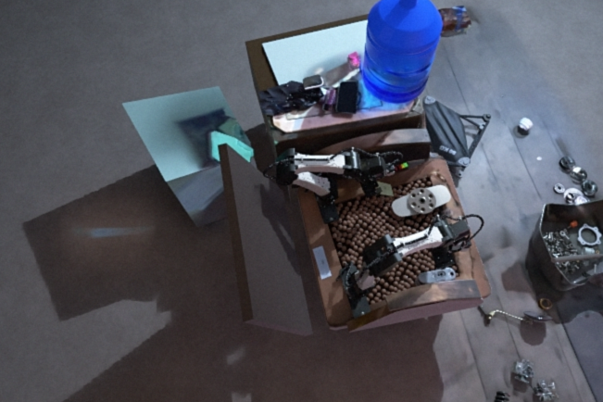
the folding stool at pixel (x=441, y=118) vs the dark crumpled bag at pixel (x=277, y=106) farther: the folding stool
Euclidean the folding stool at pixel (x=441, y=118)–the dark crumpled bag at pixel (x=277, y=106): 1.1m
